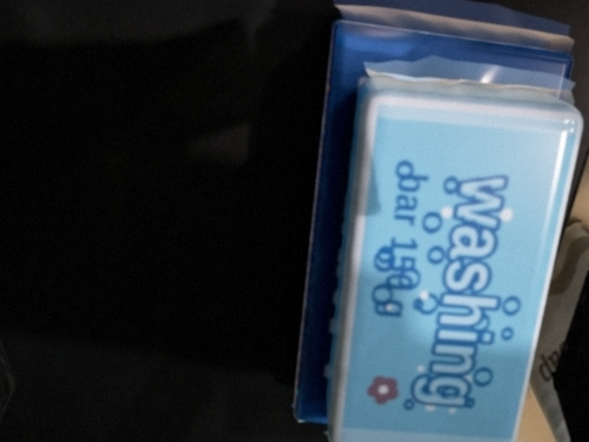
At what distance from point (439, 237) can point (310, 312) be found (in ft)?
0.169

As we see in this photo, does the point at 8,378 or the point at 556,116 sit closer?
the point at 8,378

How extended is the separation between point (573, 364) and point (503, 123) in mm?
70

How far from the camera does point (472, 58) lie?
18.3 centimetres

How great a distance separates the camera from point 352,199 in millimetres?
173

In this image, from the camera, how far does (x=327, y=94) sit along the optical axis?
7.41 inches

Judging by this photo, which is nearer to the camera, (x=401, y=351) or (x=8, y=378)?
(x=8, y=378)

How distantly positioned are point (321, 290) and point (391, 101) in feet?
0.210

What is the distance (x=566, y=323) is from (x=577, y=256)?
0.107 ft

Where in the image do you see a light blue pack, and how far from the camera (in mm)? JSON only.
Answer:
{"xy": [461, 246], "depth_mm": 171}

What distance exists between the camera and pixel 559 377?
0.370 feet

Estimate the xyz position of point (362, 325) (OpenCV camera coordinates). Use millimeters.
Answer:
(17, 26, 179)

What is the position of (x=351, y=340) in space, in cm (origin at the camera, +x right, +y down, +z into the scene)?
(1.4, 3.0, 18.0)

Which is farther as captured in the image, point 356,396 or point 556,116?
point 356,396

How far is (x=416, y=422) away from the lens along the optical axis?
0.187 meters

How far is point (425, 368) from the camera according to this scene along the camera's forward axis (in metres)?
0.182

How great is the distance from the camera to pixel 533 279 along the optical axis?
174 millimetres

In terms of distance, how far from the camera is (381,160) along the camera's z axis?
165 millimetres
